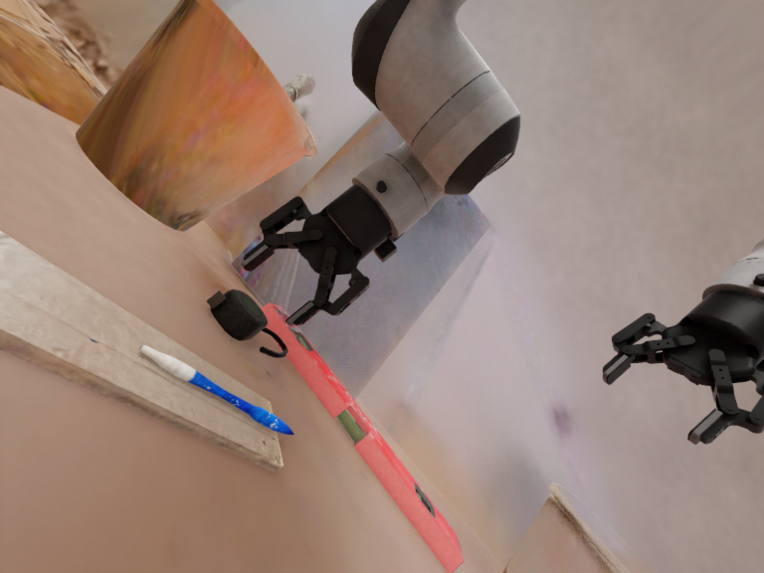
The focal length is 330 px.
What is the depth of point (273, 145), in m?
0.428
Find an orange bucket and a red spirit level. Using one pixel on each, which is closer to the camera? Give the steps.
Orange bucket: at (168, 108), depth ≈ 36.8 cm
Red spirit level: at (316, 366), depth ≈ 47.8 cm
Comparison: 36.8 < 47.8
Closer to the camera: orange bucket
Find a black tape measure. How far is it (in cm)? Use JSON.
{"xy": [238, 315], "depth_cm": 36.2}
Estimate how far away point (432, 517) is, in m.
0.440
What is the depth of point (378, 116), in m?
0.636
